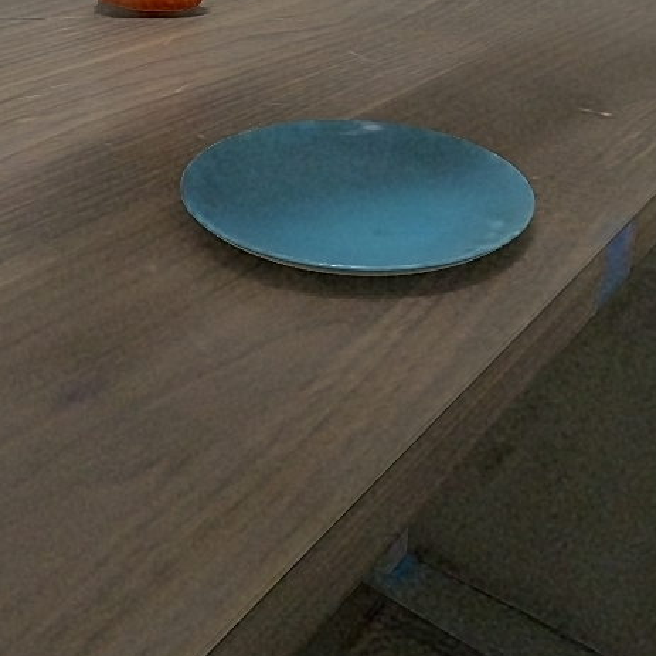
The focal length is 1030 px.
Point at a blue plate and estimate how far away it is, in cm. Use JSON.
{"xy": [274, 197], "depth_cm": 29.4}
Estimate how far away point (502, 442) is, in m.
1.18
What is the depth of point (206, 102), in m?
0.37
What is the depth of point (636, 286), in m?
1.02
